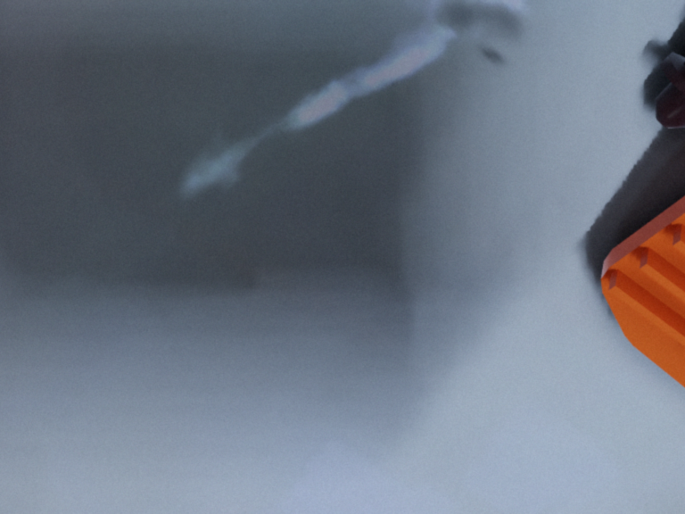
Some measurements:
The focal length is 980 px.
The spot at pixel (52, 347) has a depth from the camera of 0.163 m.
The distance of the spot at pixel (28, 283) from the spot at pixel (52, 347) is about 0.012 m.
From the viewpoint of this photo, the spot at pixel (351, 95) is 0.139 m away.
